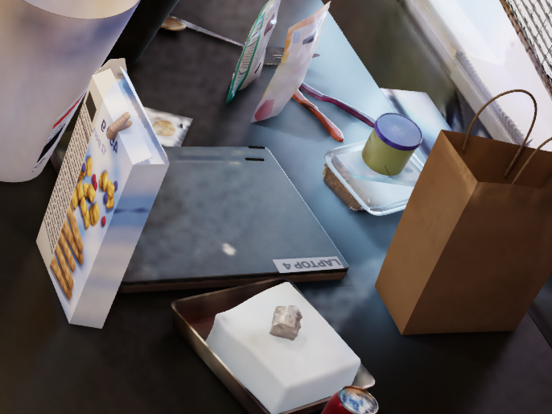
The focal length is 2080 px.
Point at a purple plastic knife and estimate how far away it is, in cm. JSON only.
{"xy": [356, 113], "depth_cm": 351.5}
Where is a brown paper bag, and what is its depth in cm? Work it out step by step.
Pixel: (484, 253)
Edge pixels: (463, 133), (463, 332)
Size in the image = 332 − 133 = 199 px
Physical size ≈ 30.4 cm
Distance from the camera = focal length × physical size / size in the image = 2080 × 30.4 / 199 = 317.7 cm
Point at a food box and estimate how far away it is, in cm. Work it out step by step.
Pixel: (117, 194)
Edge pixels: (65, 312), (138, 97)
Size in the image = √((138 − 65)² + (312 − 97)²) = 227 px
Physical size ≈ 31.4 cm
Distance from the camera = focal length × physical size / size in the image = 2080 × 31.4 / 227 = 287.7 cm
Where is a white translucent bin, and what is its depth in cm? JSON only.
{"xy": [37, 79], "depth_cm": 288.6}
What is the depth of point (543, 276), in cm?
311.4
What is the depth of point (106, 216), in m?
2.709
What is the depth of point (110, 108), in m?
2.719
